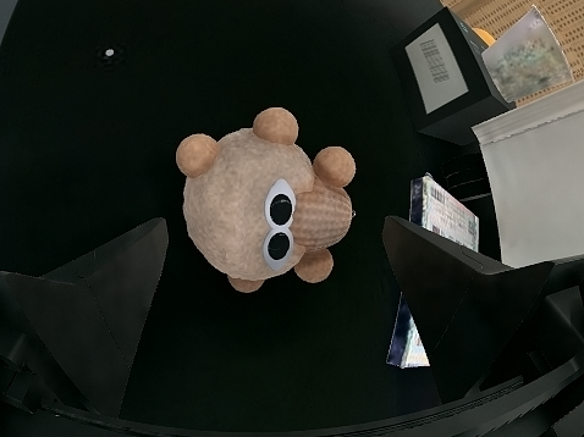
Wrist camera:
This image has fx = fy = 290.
### Which of the dark grey box at (453, 78) and the plush keychain at (255, 225) is at the front, depth-wise?
The plush keychain.

### Which of the spot at (511, 82) and the spot at (148, 183) is at the front, depth-wise?
The spot at (148, 183).

### Which of the spot at (18, 338) and the spot at (251, 97) is at the front, depth-wise?
The spot at (18, 338).

### Which of the spot at (279, 305) and the spot at (405, 322) is at the front, depth-wise?
The spot at (279, 305).

### If I drew a straight line from the dark grey box at (453, 78) to the plush keychain at (255, 225), how long would it be, in mm?
229 mm.

### Is the spot at (541, 144) less than 310 mm from the camera? Return a boolean.
True

